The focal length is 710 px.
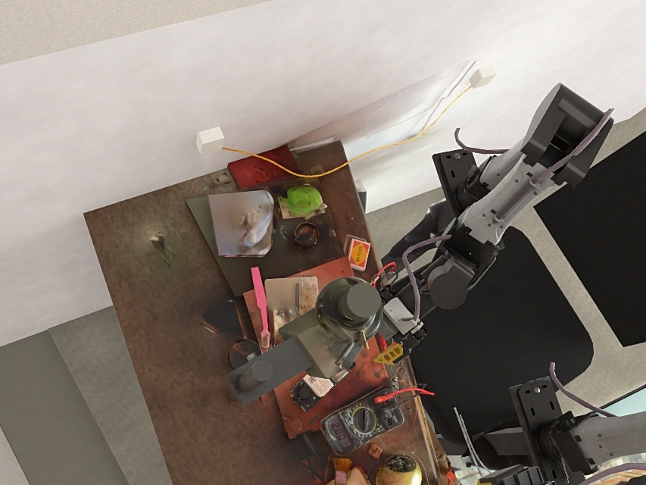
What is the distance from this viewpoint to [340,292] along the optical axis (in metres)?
1.047

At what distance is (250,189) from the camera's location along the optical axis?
1.262 metres

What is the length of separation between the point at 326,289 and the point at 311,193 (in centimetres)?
27.0

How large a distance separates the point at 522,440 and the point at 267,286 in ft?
1.826

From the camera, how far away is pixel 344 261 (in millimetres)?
1258

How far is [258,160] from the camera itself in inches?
50.19

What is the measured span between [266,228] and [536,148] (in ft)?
1.553

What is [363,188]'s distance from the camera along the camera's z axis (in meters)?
1.745

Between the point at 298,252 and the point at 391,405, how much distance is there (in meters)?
0.304

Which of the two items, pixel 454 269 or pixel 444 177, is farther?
pixel 444 177

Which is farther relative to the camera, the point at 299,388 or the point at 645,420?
the point at 299,388

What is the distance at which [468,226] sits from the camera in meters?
1.092

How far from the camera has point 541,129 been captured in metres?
0.954

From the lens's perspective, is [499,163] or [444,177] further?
[444,177]

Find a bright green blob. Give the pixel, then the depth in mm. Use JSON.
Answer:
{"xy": [298, 204], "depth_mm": 1261}

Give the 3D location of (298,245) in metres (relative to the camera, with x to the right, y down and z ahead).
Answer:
(-0.044, 0.006, 1.244)

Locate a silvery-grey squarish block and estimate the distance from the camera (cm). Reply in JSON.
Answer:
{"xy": [237, 223], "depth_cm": 120.3}

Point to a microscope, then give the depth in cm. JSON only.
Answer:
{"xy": [326, 348], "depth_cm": 103.7}

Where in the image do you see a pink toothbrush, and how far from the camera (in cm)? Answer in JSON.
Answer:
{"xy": [257, 283], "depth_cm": 120.7}

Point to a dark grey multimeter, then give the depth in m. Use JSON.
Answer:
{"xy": [362, 430], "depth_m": 1.149}

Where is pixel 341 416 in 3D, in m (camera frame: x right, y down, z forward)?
(0.029, 0.280, 1.149)

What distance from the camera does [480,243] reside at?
1104mm
